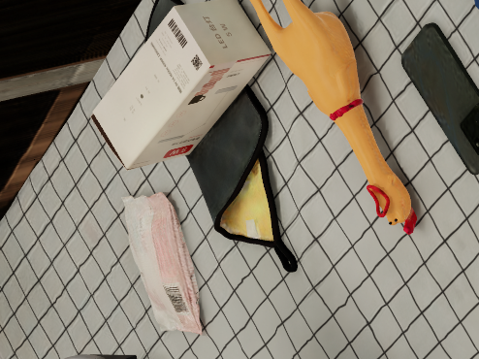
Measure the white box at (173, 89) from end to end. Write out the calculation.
Actual size ≈ 22.6 cm
Endpoints: (118, 158), (241, 6)
Size in pixels = √((241 − 118)² + (158 − 6)²) = 196 px
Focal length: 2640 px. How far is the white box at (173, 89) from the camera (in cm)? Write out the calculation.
Distance from the camera = focal length × actual size ÷ size in pixels = 2640 × 22.6 ÷ 196 = 304.4 cm
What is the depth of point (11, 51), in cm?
373.0
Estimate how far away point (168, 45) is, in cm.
292.0
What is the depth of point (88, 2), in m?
3.694
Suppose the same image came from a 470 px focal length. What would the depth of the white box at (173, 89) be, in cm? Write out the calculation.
Distance from the camera = focal length × actual size ÷ size in pixels = 470 × 22.6 ÷ 196 = 54.2 cm
